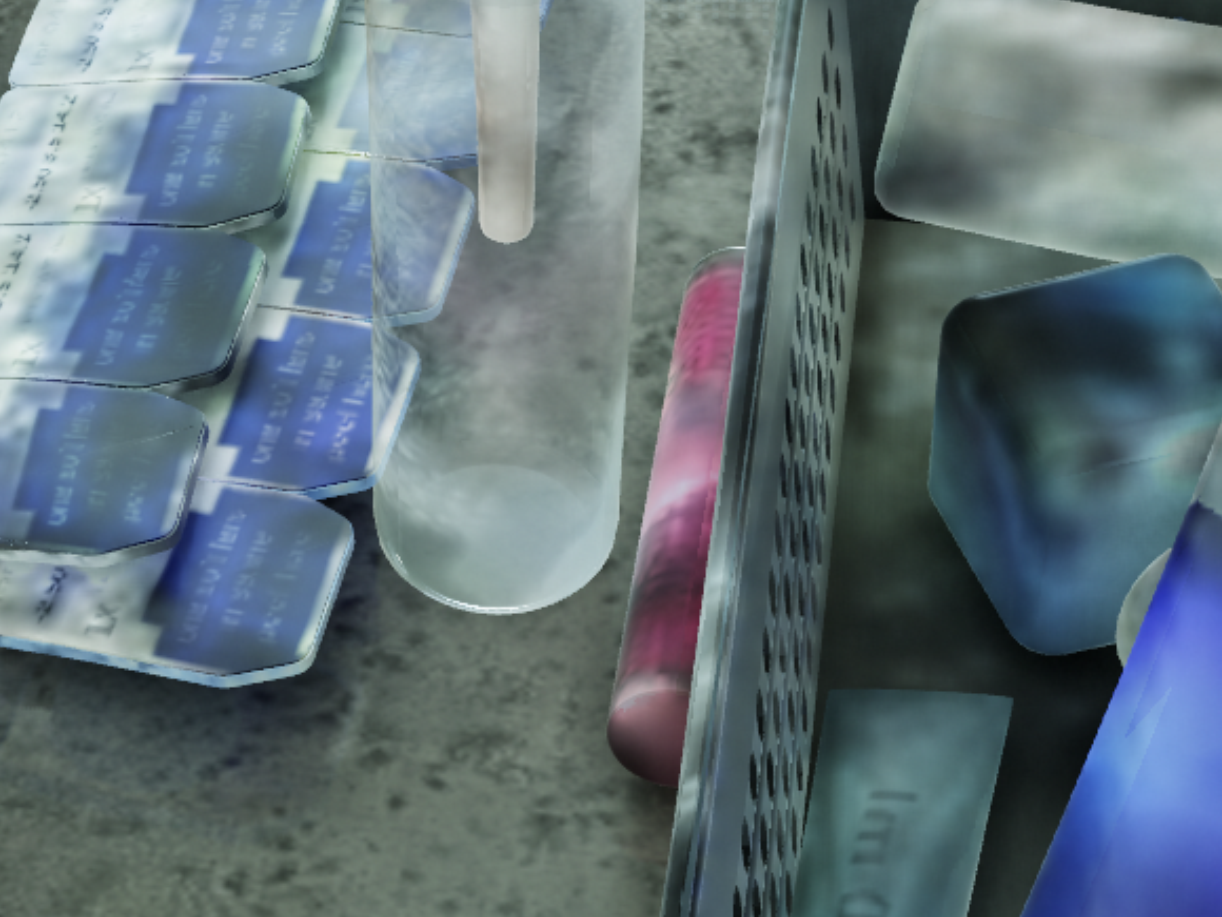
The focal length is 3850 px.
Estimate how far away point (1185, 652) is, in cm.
39.2
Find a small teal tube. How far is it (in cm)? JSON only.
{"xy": [902, 759], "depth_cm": 42.0}
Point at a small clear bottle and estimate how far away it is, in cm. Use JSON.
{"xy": [536, 329], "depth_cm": 41.6}
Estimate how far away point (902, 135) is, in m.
0.452
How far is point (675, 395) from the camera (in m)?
0.459
